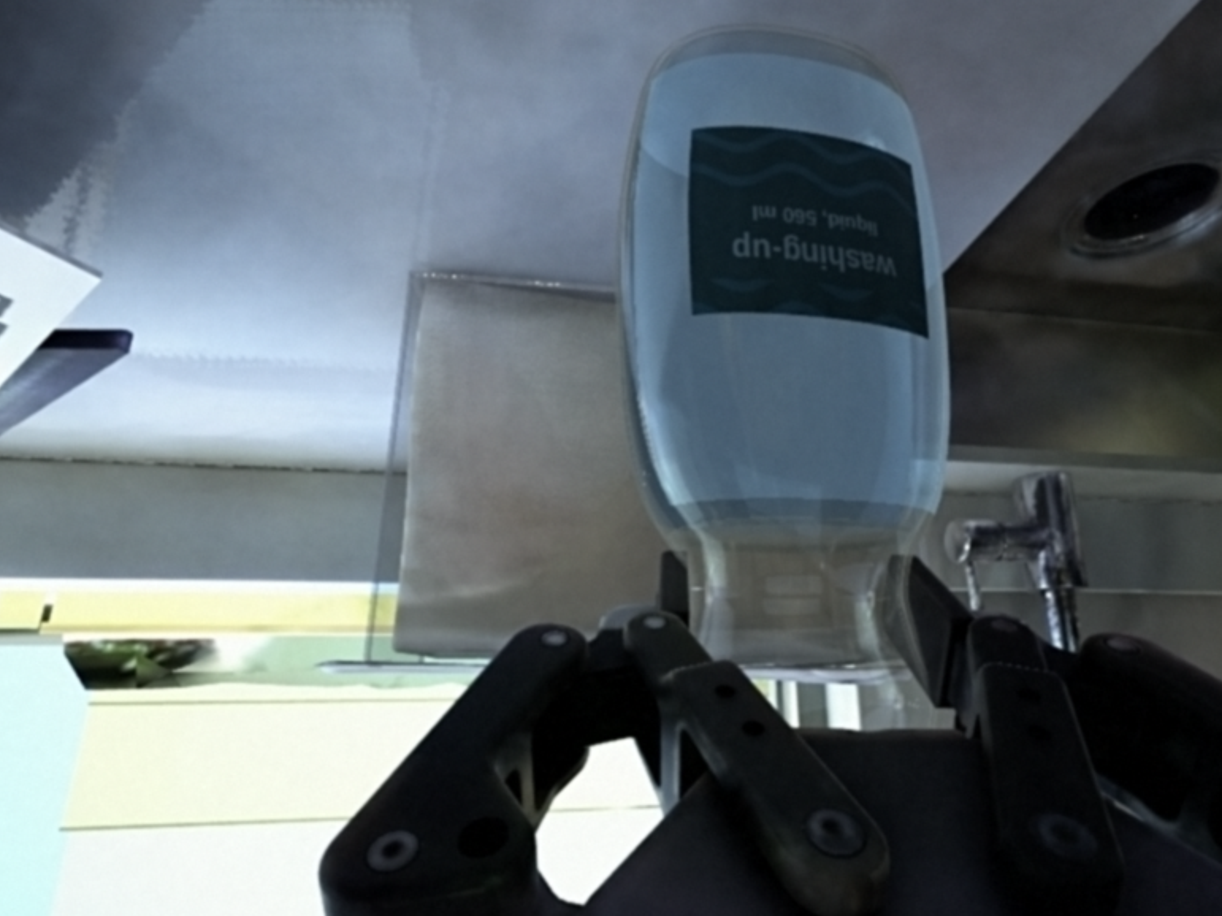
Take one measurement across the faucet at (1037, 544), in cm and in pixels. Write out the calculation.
Actual size ≈ 11.0 cm
Edges: (1026, 475), (1045, 589)
Size in pixels = √((1045 - 1026)² + (589 - 475)²) = 116 px
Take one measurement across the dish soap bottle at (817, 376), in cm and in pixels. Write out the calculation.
Actual size ≈ 8.2 cm
Edges: (620, 382), (949, 373)
Size in pixels = √((949 - 620)² + (382 - 373)²) = 329 px
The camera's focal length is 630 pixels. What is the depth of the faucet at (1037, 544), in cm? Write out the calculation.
Distance = focal length × actual size / size in pixels = 630 × 11.0 / 116 = 59.7 cm
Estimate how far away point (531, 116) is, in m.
0.21
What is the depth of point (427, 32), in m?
0.18
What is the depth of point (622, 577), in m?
0.28
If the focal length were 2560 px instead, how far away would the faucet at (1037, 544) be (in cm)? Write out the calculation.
Distance = focal length × actual size / size in pixels = 2560 × 11.0 / 116 = 242.8 cm
